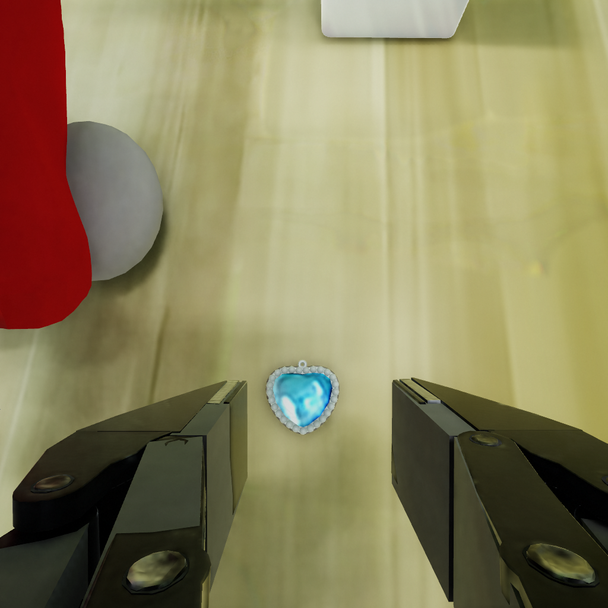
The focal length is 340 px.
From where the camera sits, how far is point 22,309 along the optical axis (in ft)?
0.32

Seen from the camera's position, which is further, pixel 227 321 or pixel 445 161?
pixel 445 161

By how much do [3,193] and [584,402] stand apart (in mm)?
228

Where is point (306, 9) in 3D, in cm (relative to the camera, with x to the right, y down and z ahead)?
(0.1, -19.3, 22.5)

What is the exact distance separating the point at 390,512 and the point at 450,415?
10.7 cm

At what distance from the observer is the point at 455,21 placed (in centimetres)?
20.8

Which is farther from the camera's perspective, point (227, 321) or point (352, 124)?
point (352, 124)

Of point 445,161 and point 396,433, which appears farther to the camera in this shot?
point 445,161

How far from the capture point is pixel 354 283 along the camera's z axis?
0.573 feet

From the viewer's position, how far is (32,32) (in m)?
0.10

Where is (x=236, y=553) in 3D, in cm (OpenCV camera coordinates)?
(-2.8, 10.4, 14.3)

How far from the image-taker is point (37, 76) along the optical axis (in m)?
0.11

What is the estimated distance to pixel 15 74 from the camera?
0.10 m

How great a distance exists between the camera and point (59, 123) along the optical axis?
0.12 meters

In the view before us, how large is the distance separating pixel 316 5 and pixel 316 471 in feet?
0.92

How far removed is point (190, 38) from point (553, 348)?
10.82 inches

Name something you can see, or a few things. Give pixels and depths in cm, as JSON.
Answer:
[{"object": "blue pendant", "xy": [295, 406], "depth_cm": 15.1}]

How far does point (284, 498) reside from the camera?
0.487 ft
